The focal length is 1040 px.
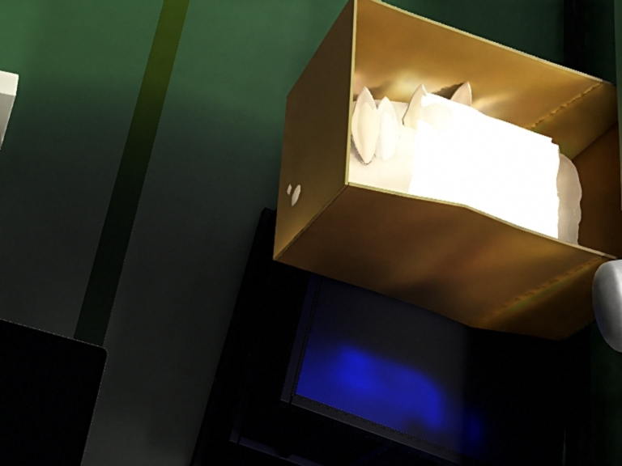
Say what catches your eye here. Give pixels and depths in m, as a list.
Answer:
- white rectangular block (479, 138): 1.536 m

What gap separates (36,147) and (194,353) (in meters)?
0.479

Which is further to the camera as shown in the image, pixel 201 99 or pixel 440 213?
pixel 201 99

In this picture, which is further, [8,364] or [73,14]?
[73,14]

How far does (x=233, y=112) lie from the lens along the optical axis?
212.5 cm

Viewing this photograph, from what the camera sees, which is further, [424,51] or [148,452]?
[148,452]

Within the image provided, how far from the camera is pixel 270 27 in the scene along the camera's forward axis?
2267 mm

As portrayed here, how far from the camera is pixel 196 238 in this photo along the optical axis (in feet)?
6.435

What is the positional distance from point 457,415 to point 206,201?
0.720m

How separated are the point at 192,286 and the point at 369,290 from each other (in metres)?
0.472

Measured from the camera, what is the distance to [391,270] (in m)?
1.490

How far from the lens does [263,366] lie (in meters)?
1.624

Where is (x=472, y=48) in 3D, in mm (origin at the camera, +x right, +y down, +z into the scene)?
(239, -272, 1531)

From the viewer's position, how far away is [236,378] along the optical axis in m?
1.757

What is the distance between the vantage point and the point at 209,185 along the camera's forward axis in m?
2.024

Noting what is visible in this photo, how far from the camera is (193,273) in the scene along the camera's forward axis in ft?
6.322

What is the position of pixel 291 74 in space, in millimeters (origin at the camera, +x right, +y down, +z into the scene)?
(-43, -341, 2232)

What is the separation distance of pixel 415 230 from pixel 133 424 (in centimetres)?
65.6
